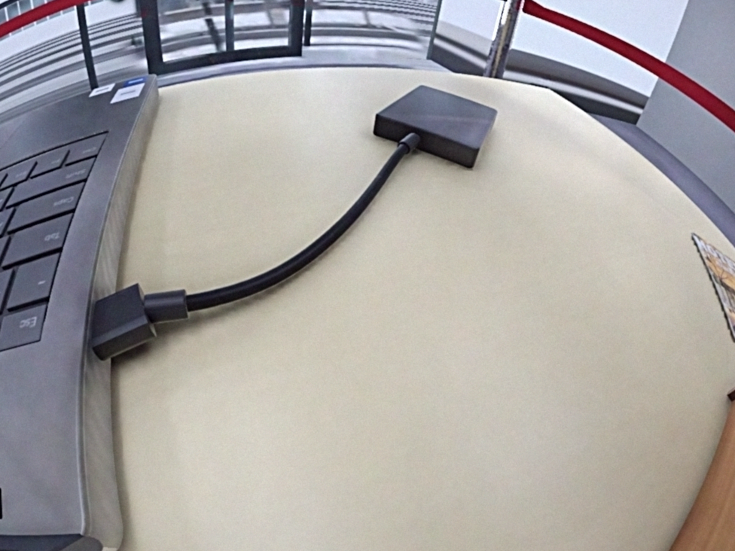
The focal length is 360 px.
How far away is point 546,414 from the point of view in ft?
0.25

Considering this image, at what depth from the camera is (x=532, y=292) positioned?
0.336ft

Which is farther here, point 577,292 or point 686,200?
point 686,200

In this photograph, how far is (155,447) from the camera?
0.06m

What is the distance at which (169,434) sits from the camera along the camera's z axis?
61 millimetres

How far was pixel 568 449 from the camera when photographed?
0.227 feet

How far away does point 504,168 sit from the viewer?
0.15m

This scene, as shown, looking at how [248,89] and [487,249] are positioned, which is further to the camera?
[248,89]

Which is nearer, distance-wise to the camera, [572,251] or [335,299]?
[335,299]

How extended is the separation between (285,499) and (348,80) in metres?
0.23

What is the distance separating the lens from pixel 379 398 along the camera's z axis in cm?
7.4

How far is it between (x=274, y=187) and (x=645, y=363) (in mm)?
138

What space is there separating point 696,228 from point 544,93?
0.19 meters

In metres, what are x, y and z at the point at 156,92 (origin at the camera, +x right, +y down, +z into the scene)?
(-0.123, -0.111, 0.169)

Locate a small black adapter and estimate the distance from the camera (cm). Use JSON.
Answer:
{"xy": [422, 123], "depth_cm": 14.9}

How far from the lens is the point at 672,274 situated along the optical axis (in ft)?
0.41

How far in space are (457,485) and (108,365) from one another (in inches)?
3.21

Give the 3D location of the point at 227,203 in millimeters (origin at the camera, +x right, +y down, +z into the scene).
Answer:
(-46, -24, 113)
